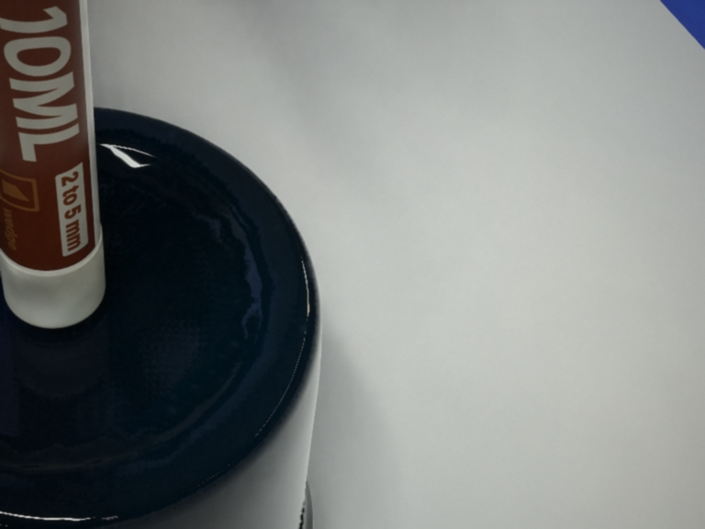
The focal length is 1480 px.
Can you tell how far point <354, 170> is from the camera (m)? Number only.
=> 0.409
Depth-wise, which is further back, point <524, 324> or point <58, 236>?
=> point <524, 324>
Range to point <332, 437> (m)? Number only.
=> 0.358
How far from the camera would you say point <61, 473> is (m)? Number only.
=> 0.243
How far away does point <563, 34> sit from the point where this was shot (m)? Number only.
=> 0.450
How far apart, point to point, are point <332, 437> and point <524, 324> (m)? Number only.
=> 0.061
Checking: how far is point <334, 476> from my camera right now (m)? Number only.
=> 0.352
